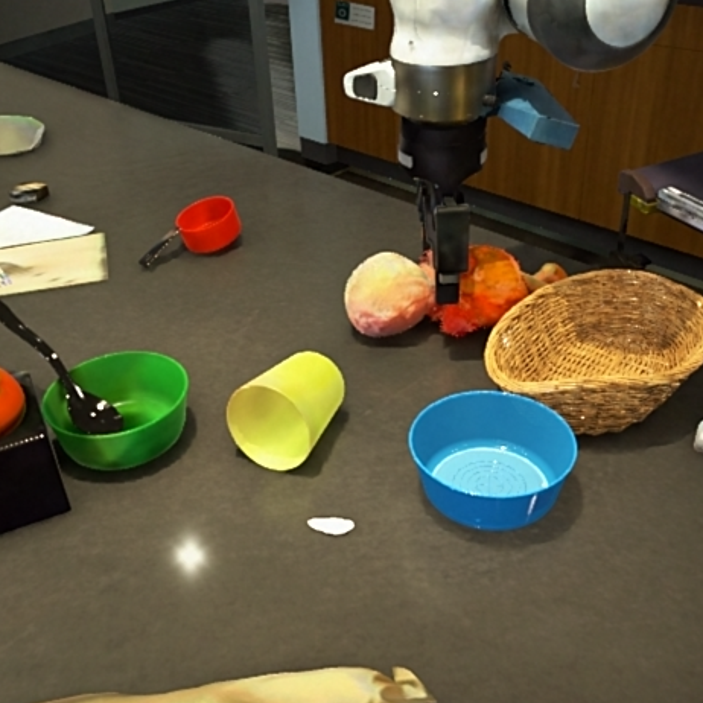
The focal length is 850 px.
> The basket @ (664, 295) and the point at (403, 530): distance?
[A] 165.9 centimetres [B] 35.5 centimetres [C] 16.4 centimetres [D] 76.8 centimetres
[B] 35.5 centimetres
> From this vantage point, how far off is the basket @ (664, 295)?
[A] 51.2 centimetres [B] 79.9 centimetres [C] 32.8 centimetres [D] 21.0 centimetres
[B] 79.9 centimetres
> What depth would a depth sensor at the camera report for the blue bowl @ (505, 472)?
[A] 66.4 centimetres [B] 46.2 centimetres [C] 22.4 centimetres [D] 32.1 centimetres
[A] 66.4 centimetres
> Depth check: is the point at (403, 530) in front of the point at (343, 364) from the camera's point of view?
[A] No [B] Yes
[B] Yes
> What's the 3D distance the blue bowl @ (505, 472) to the point at (12, 521)?
[A] 111.1 centimetres [B] 53.6 centimetres [C] 77.2 centimetres [D] 37.2 centimetres
[D] 37.2 centimetres
> Compute the depth of the point at (662, 475) in camera coordinates.
[A] 65.9 centimetres [B] 117.1 centimetres
[A] 65.9 centimetres
> What distance separates the point at (343, 364) from the point at (110, 580)?
[A] 14.7 centimetres [B] 30.0 centimetres
[B] 30.0 centimetres
> what depth is the point at (110, 580) at
[A] 37.3 centimetres [B] 59.1 centimetres
[B] 59.1 centimetres
